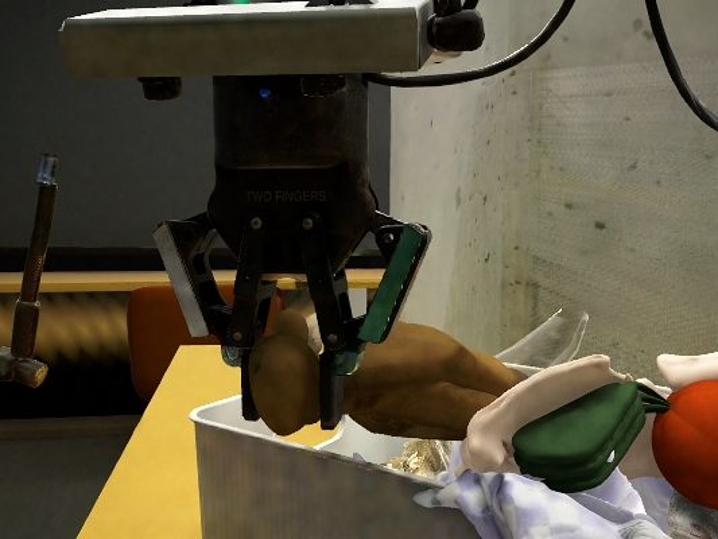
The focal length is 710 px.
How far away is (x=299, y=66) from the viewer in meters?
0.247

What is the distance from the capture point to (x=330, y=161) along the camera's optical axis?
0.319m

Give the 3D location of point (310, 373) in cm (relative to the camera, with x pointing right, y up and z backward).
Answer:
(-2.4, -5.2, -35.1)

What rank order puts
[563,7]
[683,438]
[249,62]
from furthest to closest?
[683,438]
[563,7]
[249,62]

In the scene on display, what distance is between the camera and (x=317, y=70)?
24.6cm

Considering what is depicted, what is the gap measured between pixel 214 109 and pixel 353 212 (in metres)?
0.081

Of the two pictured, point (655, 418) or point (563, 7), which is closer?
point (563, 7)

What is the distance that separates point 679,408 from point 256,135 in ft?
0.891

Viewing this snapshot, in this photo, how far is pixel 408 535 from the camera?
0.403 m

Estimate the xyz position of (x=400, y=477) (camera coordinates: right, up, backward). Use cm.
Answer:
(2.3, -11.7, -39.7)

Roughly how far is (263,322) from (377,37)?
0.178m

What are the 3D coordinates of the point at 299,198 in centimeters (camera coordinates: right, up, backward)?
(-2.8, 3.4, -33.8)

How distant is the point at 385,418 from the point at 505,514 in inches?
4.20

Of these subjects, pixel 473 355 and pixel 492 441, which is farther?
pixel 473 355

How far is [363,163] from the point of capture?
33.5 cm

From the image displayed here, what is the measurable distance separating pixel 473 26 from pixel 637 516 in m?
0.245

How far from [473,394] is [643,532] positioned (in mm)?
125

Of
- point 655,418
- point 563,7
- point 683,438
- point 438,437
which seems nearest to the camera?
point 563,7

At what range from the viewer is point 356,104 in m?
0.326

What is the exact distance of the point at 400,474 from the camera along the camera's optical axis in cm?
39.7

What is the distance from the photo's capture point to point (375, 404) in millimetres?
392

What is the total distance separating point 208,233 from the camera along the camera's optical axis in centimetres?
35.7
